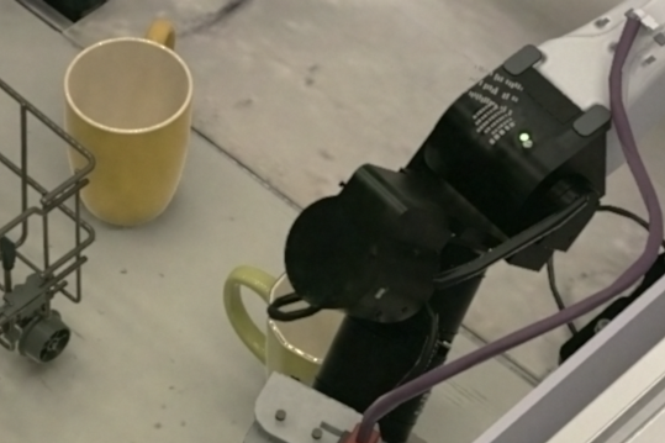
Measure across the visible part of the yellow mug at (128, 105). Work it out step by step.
Actual size ≈ 12.0 cm
Opposite edges: (128, 37), (128, 225)
Apparent size = 225 − 37 = 188 px
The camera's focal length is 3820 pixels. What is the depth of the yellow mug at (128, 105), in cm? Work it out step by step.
Depth = focal length × actual size / apparent size = 3820 × 12.0 / 188 = 243.8 cm
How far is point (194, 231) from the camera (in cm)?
242.8
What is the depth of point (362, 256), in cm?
186.0
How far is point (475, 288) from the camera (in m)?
1.940
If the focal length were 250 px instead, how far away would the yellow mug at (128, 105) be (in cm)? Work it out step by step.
Depth = focal length × actual size / apparent size = 250 × 12.0 / 188 = 16.0 cm
